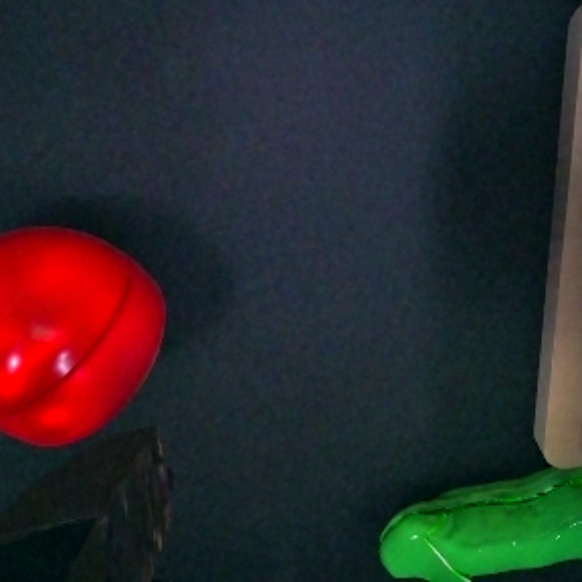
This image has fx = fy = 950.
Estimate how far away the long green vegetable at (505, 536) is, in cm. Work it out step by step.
Real size ≈ 2.1 cm
Opposite edges: (500, 505), (511, 569)
Apparent size = sqrt((511 - 500)^2 + (569 - 505)^2) = 65 px
Depth = focal length * real size / apparent size = 950 * 2.1 / 65 = 30.7 cm
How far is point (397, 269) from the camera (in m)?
0.278
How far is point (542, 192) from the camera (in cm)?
26.9
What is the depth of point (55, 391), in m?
0.220
